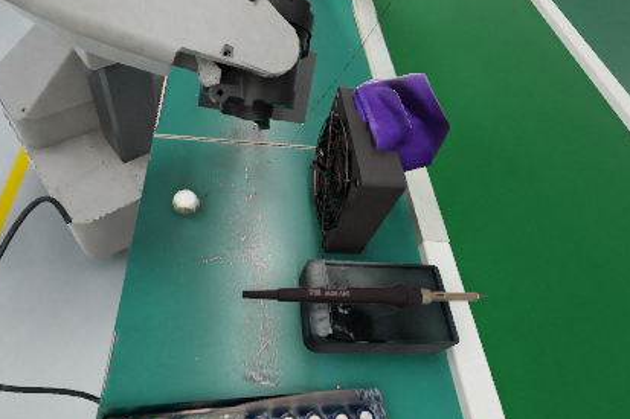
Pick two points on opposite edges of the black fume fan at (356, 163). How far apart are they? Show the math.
True size ≈ 15.2 cm
Opposite edges: (348, 86), (366, 245)
Size in pixels = √((366 - 348)² + (245 - 86)²) = 160 px
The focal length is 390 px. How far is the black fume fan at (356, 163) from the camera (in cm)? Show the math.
Distance = focal length · true size / size in pixels = 390 · 15.2 / 160 = 37.0 cm
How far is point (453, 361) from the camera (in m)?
0.350
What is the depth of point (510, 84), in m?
0.628
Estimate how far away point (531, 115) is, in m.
0.589
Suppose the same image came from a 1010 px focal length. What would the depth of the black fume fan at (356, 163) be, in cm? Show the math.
Distance = focal length · true size / size in pixels = 1010 · 15.2 / 160 = 96.0 cm
